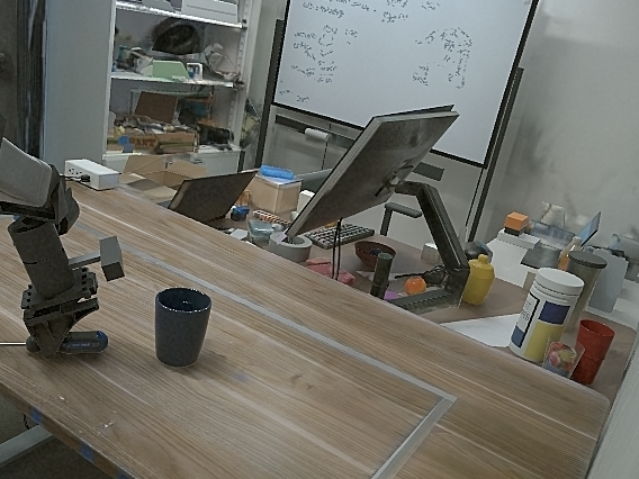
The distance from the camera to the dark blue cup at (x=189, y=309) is 0.99 m.
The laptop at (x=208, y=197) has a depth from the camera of 1.82 m.
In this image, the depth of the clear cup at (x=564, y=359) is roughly 1.35 m.
